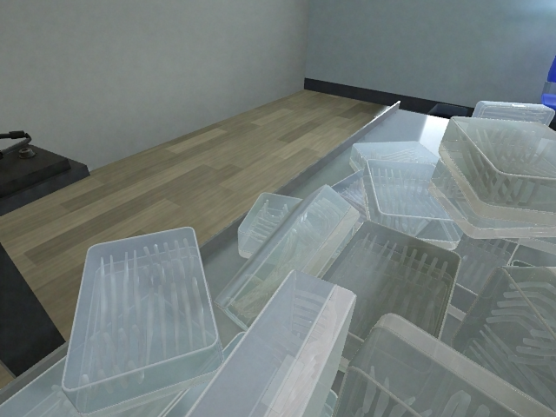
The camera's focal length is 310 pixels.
**Question:** Answer this for the image: the floss pick box at (500, 155) closer to the camera than the spot at (72, 177)?
**Answer:** yes

**Question:** Say the depth of the spot at (49, 339). In m, please. Roughly is fine. Digits only.
**Answer:** 0.35

**Question:** How far does the spot at (44, 328) lie from the point of view of this shot, in m? Roughly is fine. Digits only.
**Answer:** 0.34

**Question:** Could you estimate how far the spot at (43, 318) is from the camera, in m? Roughly is fine. Digits only.
**Answer:** 0.34

**Question:** From the camera's point of view, is the spot at (36, 321) more than 0.5 metres away?
**Answer:** no

**Question:** The spot at (14, 148) — depth, in m? Roughly is fine. Digits only.
**Answer:** 0.29

**Question:** The spot at (36, 321) to the floss pick box at (500, 155), how far, in m? Roughly is fine. Digits only.
**Answer:** 0.44

**Question:** is the camera less than 0.18 metres away from the spot at (15, 340)
**Answer:** no

